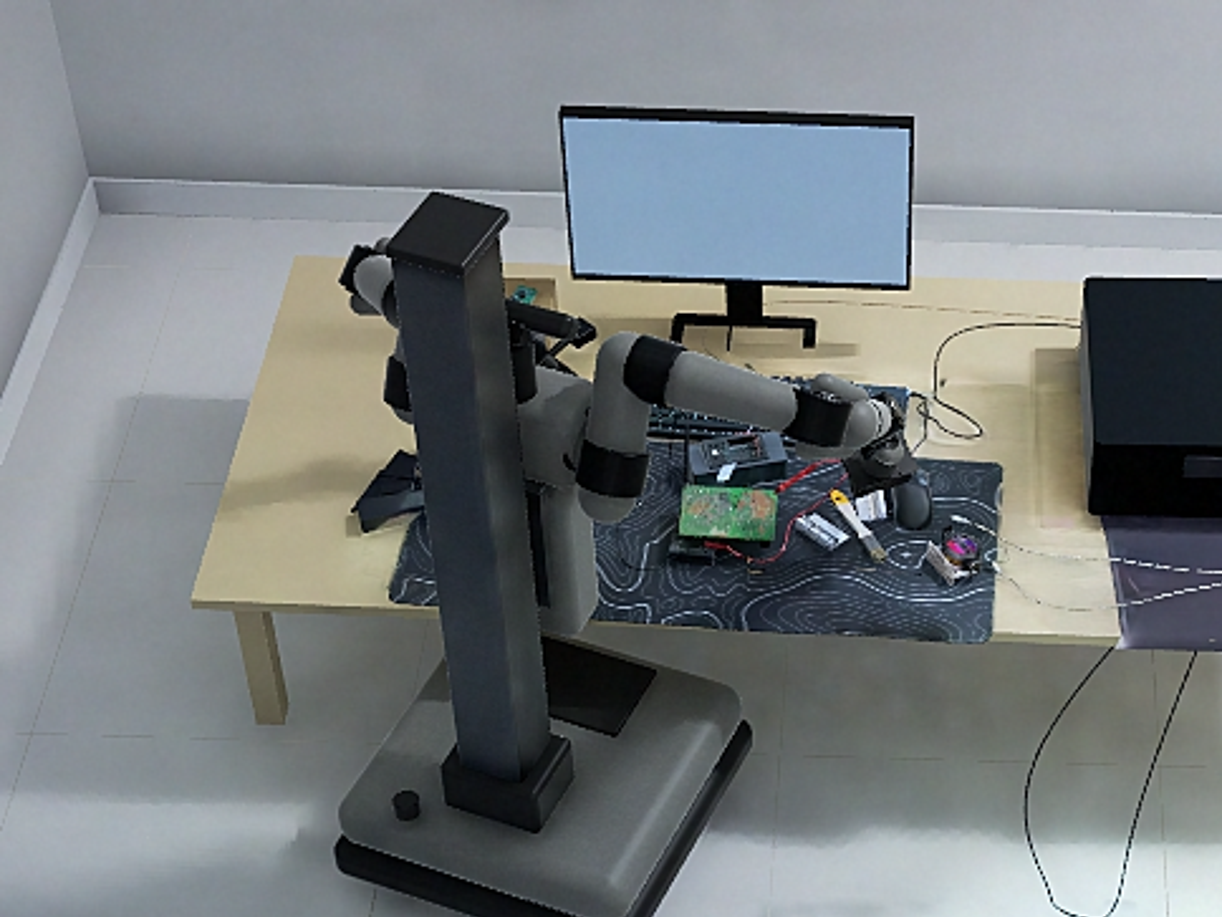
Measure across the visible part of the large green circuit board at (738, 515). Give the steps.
Physical size ≈ 14.2 cm
Opposite edges: (682, 511), (774, 519)
Apparent size = √((774 - 682)² + (519 - 511)²) = 92 px
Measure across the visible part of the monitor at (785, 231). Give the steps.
Physical size ≈ 54.7 cm
Opposite edges: (568, 225), (911, 235)
Apparent size = √((911 - 568)² + (235 - 225)²) = 343 px
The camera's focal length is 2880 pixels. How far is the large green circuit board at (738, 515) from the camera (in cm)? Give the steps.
Depth = focal length · physical size / apparent size = 2880 · 14.2 / 92 = 444.5 cm
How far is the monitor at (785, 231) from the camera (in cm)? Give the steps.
Depth = focal length · physical size / apparent size = 2880 · 54.7 / 343 = 459.3 cm
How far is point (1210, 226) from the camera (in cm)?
544.5
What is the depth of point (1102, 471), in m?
4.394
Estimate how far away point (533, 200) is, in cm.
550.2
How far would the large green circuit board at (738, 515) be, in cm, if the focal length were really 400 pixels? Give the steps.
Depth = focal length · physical size / apparent size = 400 · 14.2 / 92 = 61.7 cm
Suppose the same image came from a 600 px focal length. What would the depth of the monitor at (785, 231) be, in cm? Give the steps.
Depth = focal length · physical size / apparent size = 600 · 54.7 / 343 = 95.7 cm
